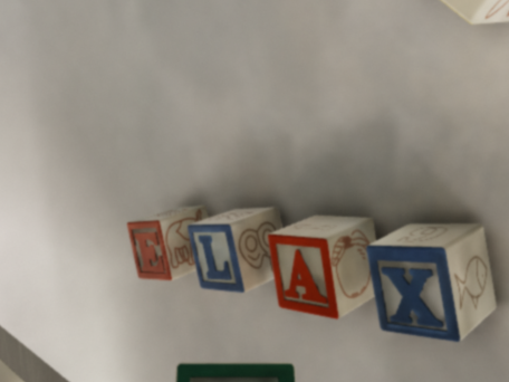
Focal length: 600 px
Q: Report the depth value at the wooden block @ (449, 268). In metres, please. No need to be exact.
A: Close to 0.18 m.
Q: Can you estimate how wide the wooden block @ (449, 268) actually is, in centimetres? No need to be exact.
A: The wooden block @ (449, 268): about 4 cm.
